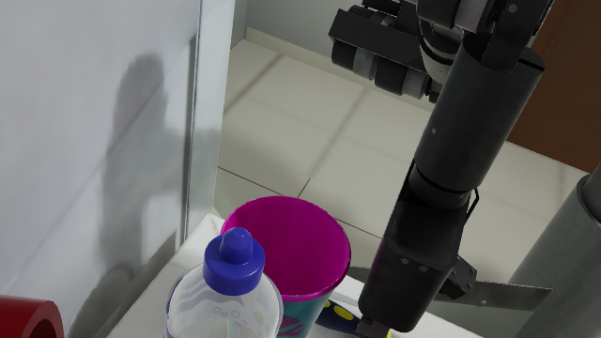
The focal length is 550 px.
Question: What's the camera's distance to the point at column 287, row 275?
A. 28.8 inches
B. 18.7 inches
C. 44.5 inches
Answer: B

Question: what depth is the point at column 589, row 330 at
A. 21.8 inches
B. 36.6 inches
Answer: B

Question: Let me know whether the point at column 495, row 58 is farther from the camera than 5 inches.
A. Yes
B. No
Answer: A

Question: 50 inches — is the point at column 564, row 236 closer than that to the camera?
A. No
B. Yes
Answer: B

Question: How far into the scene is the point at column 428, row 298, counting from the camera?
A. 6.3 inches
B. 13.7 inches
C. 2.9 inches
D. 1.3 inches
Answer: B

Question: Camera-to-point at column 33, row 301 range?
A. 17.1 inches
B. 8.3 inches
Answer: B

Question: Please tell me the depth of the point at column 454, row 50 as seen from the camera.
A. 15.5 inches
B. 60.3 inches
C. 7.8 inches
D. 30.5 inches
Answer: A

